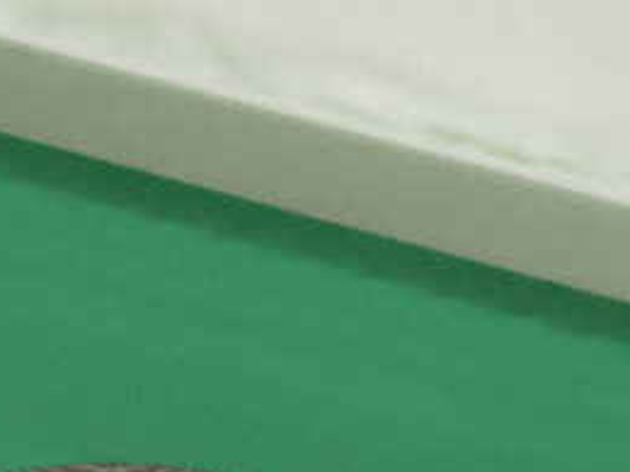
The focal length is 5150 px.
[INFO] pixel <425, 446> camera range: 51.6 centimetres
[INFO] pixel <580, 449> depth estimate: 51.6 centimetres
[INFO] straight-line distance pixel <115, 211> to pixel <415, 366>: 3.6 centimetres
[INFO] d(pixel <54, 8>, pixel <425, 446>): 5.9 centimetres
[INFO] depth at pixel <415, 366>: 52.1 centimetres
